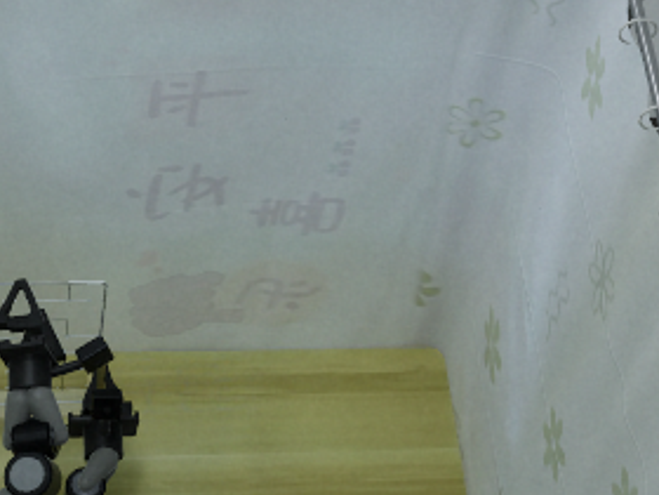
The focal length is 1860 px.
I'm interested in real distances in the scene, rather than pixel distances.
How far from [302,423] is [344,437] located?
2.79 inches

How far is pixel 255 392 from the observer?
2.98 meters

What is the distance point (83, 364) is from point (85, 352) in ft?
0.05

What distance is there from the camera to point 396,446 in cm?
296.9

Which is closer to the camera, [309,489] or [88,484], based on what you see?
[88,484]

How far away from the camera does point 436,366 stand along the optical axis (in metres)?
3.06

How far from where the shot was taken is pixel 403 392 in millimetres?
3027

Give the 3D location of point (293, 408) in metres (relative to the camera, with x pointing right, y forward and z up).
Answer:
(-0.058, 2.976, -0.257)

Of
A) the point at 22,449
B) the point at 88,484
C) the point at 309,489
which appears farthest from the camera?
the point at 309,489

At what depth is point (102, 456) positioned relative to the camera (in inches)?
105.53

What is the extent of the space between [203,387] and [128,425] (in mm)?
256

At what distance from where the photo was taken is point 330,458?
2938 mm

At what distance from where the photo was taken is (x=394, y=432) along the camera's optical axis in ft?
9.79

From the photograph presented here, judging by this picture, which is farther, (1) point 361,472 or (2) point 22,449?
(1) point 361,472

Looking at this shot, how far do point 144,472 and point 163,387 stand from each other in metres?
0.15

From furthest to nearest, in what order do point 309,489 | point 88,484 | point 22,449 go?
point 309,489 → point 88,484 → point 22,449

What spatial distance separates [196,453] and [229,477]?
6.4 cm

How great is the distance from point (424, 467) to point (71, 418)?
590 millimetres

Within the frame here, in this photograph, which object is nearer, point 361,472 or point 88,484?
point 88,484

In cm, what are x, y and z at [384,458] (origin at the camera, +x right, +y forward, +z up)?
(8.8, 295.4, -33.3)

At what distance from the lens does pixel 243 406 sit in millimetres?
2964

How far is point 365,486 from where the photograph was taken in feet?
9.58

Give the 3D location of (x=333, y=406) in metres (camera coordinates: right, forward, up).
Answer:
(0.006, 2.991, -0.254)
